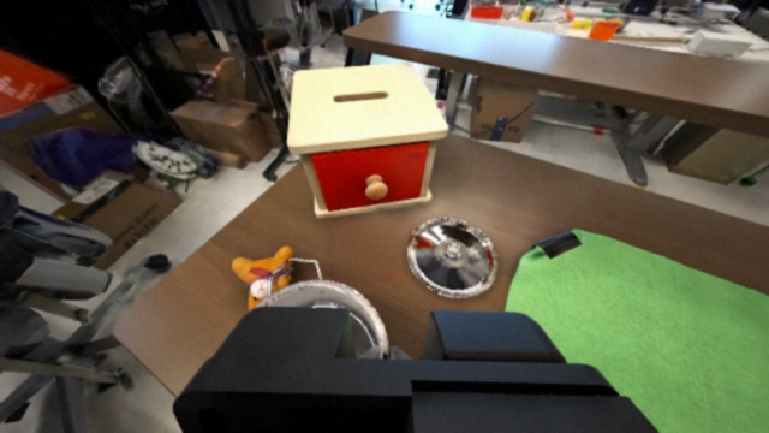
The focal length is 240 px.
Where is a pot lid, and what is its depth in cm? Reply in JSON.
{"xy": [465, 250], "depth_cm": 26.4}
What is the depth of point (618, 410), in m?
0.03
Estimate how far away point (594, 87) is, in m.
0.24
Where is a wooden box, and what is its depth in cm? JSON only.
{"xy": [351, 167], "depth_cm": 24.0}
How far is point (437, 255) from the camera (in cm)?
26.0
